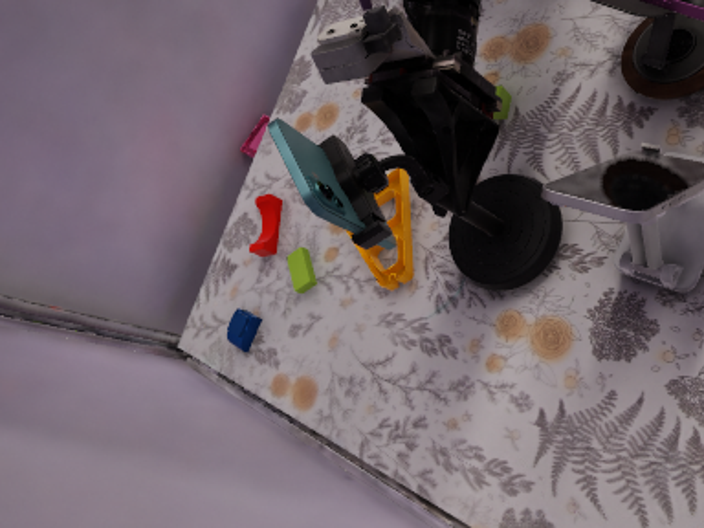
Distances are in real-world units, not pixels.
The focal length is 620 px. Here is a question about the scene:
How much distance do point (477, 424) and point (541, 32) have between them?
405 mm

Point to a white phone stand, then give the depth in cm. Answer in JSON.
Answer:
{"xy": [655, 259], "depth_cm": 46.1}

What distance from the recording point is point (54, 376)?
599mm

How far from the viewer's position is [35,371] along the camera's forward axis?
595 mm

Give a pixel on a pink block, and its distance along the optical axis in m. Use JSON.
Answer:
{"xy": [257, 132], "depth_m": 0.909}

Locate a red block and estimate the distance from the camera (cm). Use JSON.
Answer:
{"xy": [274, 209], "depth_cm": 80.1}

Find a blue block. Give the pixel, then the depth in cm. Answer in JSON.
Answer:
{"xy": [244, 329], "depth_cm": 76.4}

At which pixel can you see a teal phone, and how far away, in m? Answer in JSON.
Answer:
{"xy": [321, 191], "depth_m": 0.372}

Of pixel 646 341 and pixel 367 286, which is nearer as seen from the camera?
pixel 646 341

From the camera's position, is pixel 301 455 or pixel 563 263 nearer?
pixel 563 263

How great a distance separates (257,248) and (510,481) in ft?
1.367

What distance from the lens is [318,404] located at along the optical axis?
0.683 meters

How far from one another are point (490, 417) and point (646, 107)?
31.3cm

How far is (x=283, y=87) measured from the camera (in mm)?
886

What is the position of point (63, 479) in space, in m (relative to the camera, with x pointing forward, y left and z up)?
(0.403, 0.182, -0.136)

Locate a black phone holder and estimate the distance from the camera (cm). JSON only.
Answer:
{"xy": [505, 222], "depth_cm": 56.7}

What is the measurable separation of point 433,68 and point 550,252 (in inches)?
8.13

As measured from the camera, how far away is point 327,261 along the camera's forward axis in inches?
28.96

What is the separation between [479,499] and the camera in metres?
0.538

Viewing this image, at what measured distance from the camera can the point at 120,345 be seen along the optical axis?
0.810m

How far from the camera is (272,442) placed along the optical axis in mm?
653

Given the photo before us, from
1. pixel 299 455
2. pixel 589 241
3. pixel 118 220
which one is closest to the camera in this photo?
pixel 589 241

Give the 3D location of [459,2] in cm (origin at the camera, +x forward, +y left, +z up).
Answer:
(47.4, -8.3, 20.2)
